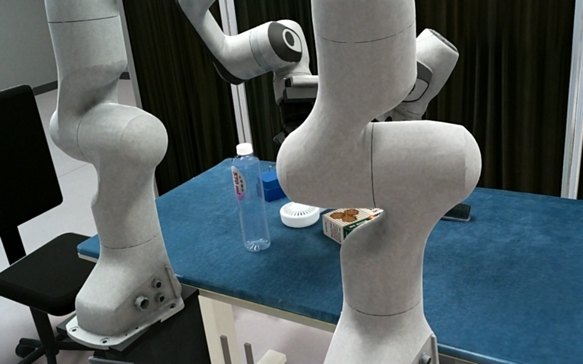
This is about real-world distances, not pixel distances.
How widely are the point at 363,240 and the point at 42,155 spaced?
4.958ft

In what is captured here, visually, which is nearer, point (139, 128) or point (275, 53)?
point (139, 128)

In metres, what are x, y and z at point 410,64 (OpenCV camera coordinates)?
(0.128, -0.126, 0.633)

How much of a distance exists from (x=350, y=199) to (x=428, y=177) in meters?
0.098

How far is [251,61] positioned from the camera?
1.223 meters

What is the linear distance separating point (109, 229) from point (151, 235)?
75 mm

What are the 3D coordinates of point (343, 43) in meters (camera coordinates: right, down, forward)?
(0.053, -0.142, 0.603)

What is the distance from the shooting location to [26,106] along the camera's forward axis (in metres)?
1.886

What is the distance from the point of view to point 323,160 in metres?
0.700

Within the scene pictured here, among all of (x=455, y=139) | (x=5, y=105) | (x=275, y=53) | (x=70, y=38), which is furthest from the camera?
(x=5, y=105)

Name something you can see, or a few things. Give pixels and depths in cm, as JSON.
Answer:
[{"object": "clear water bottle", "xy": [253, 223], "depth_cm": 124.4}]

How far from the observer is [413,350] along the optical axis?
791 mm

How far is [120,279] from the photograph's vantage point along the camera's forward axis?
40.53 inches

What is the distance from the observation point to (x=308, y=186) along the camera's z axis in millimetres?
727

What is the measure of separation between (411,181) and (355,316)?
0.220 metres

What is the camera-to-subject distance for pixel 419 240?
0.743 m

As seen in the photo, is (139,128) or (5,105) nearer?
(139,128)

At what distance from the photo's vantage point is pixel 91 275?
3.474 feet
